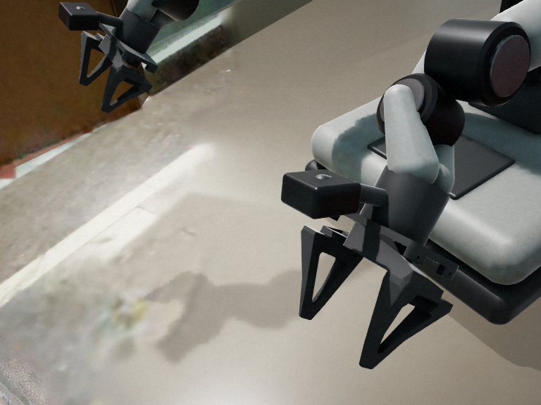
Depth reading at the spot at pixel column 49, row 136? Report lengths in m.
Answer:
approximately 1.41 meters
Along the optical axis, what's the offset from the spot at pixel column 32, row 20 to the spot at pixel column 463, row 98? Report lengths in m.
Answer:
approximately -0.83 meters
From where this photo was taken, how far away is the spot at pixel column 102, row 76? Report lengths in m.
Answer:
approximately 1.44 meters
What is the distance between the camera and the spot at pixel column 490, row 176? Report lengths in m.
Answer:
approximately 0.86 meters
